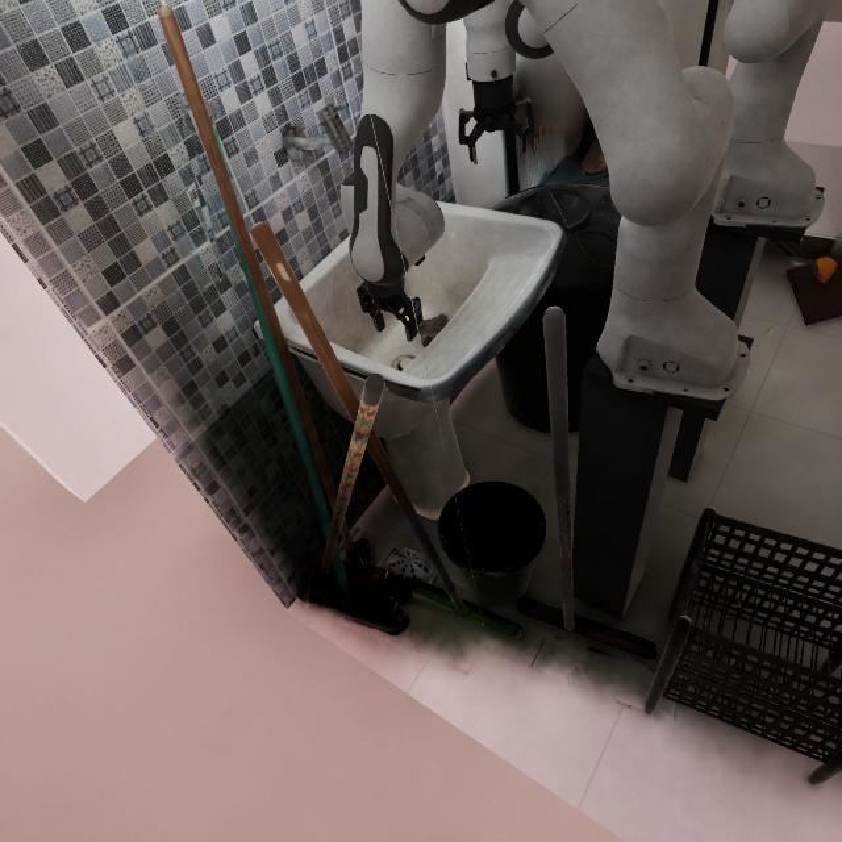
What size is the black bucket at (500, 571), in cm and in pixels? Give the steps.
Actual size ≈ 28.3 cm
Edge pixels: (463, 488), (528, 580)
Apparent size = √((528 - 463)² + (580 - 488)²) = 113 px
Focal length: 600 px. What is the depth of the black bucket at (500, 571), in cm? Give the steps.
Distance = focal length × actual size / apparent size = 600 × 28.3 / 113 = 150.3 cm
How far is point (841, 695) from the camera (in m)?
0.955
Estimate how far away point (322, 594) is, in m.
1.609
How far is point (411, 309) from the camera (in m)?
1.138
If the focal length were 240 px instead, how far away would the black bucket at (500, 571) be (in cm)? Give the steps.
Distance = focal length × actual size / apparent size = 240 × 28.3 / 113 = 60.1 cm
